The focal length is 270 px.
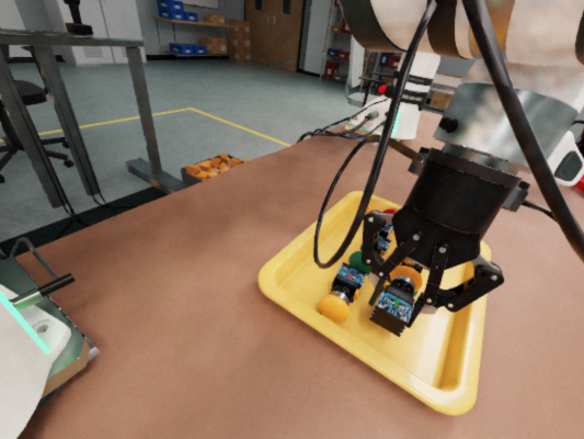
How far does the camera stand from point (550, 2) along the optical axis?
4.67 inches

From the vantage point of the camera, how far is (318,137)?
2.902 ft

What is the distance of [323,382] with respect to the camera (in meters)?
0.28

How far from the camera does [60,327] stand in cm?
25.6

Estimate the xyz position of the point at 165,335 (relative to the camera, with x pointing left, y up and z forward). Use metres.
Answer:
(0.139, -0.128, 0.305)

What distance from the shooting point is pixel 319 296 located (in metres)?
0.36

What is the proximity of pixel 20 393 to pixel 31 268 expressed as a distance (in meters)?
0.22

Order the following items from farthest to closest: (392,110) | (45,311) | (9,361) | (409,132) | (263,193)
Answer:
(409,132)
(263,193)
(45,311)
(9,361)
(392,110)

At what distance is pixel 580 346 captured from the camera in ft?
1.14

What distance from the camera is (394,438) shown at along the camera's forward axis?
0.814 ft

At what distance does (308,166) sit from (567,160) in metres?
0.53

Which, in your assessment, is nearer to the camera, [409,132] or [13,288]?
[13,288]

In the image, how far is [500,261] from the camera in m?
0.47

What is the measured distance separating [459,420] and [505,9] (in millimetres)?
335

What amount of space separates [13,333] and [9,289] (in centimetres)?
12.5

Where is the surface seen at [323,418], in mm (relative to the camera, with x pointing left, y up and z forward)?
(-30, -187, 256)

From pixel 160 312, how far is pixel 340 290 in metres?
0.22

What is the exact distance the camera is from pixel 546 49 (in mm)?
135

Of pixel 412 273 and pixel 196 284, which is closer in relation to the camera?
pixel 412 273

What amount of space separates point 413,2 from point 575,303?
513mm

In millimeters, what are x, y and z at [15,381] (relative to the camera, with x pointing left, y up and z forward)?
(200, -117, 203)

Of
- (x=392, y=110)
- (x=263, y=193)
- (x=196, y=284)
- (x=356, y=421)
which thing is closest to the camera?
(x=392, y=110)

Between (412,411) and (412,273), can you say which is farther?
(412,273)
